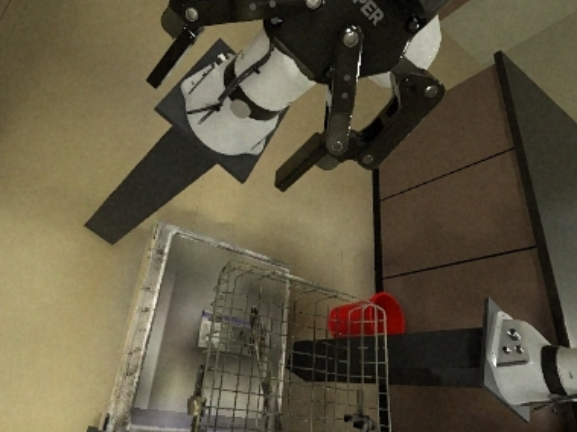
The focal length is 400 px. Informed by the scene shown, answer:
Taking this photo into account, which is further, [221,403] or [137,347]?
[221,403]

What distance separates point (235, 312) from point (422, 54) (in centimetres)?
110.7

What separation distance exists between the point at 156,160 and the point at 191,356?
66.9 cm

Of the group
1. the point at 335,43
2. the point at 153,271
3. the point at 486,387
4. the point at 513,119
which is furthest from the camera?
the point at 513,119

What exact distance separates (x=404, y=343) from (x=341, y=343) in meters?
0.28

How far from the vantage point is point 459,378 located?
1.16 m

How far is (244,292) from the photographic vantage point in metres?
1.43

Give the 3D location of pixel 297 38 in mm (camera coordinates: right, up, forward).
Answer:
(4, 87, 193)

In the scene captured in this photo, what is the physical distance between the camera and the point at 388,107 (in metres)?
0.23

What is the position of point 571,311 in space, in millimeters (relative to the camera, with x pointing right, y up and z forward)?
(981, -325, 1476)

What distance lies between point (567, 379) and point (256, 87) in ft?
3.00

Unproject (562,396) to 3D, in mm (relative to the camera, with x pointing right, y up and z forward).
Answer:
(587, -384, 923)

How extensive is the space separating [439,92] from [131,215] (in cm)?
106.7

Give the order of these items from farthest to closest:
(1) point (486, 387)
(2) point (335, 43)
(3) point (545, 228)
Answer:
(3) point (545, 228), (1) point (486, 387), (2) point (335, 43)

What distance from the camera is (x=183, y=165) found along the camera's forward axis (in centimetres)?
85.6

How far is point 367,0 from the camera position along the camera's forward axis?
18.4 cm

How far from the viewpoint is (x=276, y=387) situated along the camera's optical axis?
1040 millimetres

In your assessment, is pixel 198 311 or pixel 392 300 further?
pixel 392 300

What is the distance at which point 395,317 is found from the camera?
6.006 ft

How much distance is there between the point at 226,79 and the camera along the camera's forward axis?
2.002 feet

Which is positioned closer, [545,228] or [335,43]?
[335,43]

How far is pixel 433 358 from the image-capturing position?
3.919 feet

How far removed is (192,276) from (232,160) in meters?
0.71
